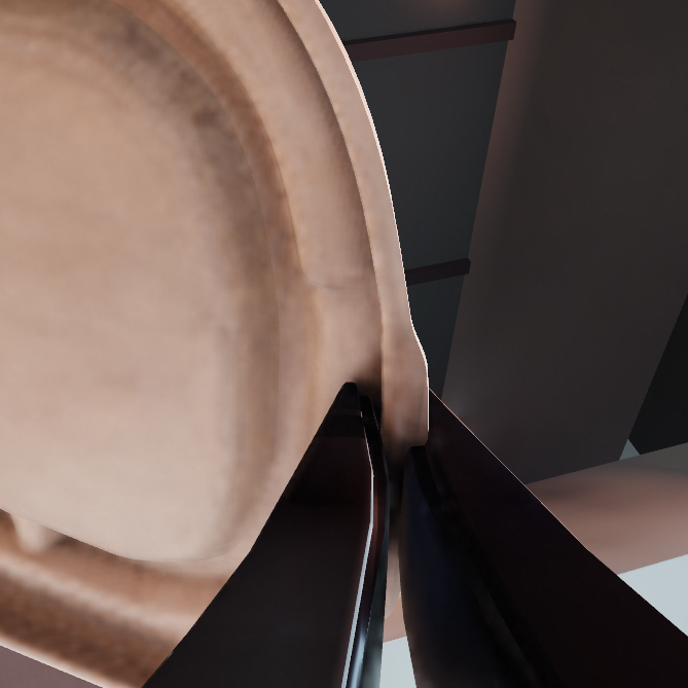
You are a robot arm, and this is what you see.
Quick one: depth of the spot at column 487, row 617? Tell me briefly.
Roughly 6.7 centimetres.
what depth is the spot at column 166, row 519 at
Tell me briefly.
Estimated at 12.5 centimetres.
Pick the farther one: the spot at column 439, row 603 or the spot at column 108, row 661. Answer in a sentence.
The more distant is the spot at column 108, row 661.
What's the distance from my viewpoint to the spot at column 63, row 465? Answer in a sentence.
I'd estimate 12.8 centimetres.
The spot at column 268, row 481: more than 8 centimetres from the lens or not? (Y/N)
Y
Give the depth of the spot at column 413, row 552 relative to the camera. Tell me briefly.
8.5 centimetres, roughly.
